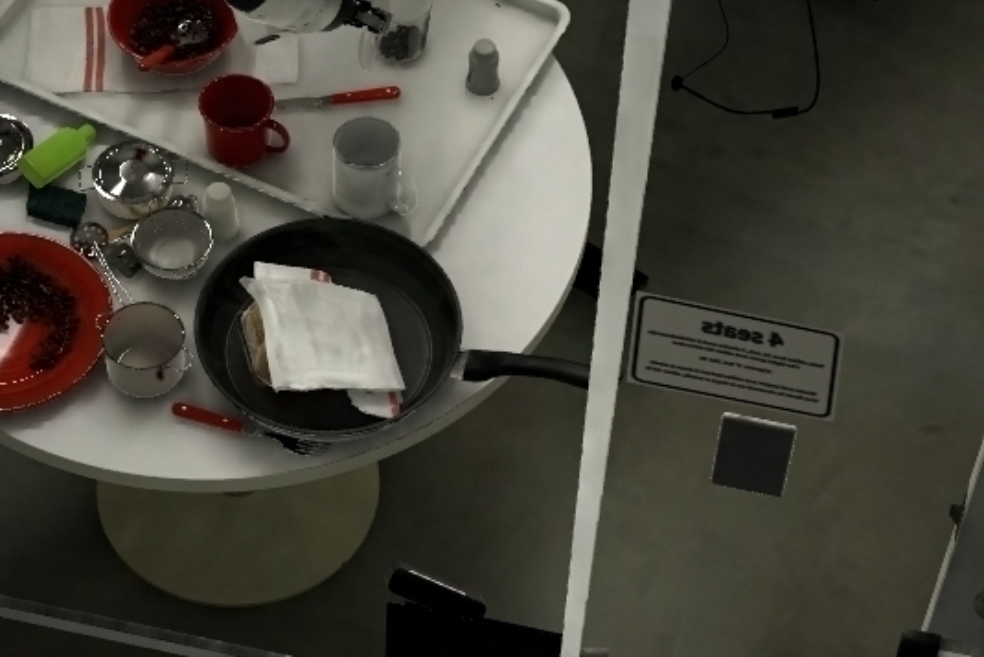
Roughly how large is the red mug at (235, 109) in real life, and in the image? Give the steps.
Physical size ≈ 11.2 cm
Endpoints: (223, 75), (255, 162)
Size in pixels = √((255 - 223)² + (162 - 75)²) = 93 px
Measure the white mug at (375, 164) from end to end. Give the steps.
Physical size ≈ 12.0 cm
Endpoints: (375, 118), (375, 217)
Size in pixels = 217 - 118 = 99 px
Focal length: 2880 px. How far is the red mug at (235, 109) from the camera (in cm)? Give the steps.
Depth = focal length · physical size / size in pixels = 2880 · 11.2 / 93 = 346.8 cm
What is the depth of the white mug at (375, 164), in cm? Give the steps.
Depth = focal length · physical size / size in pixels = 2880 · 12.0 / 99 = 349.1 cm
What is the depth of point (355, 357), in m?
3.292
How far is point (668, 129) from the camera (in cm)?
456.3
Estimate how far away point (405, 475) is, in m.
4.141
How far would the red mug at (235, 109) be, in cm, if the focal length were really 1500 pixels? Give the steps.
Depth = focal length · physical size / size in pixels = 1500 · 11.2 / 93 = 180.6 cm
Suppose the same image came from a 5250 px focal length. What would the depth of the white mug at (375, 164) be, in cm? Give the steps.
Depth = focal length · physical size / size in pixels = 5250 · 12.0 / 99 = 636.4 cm
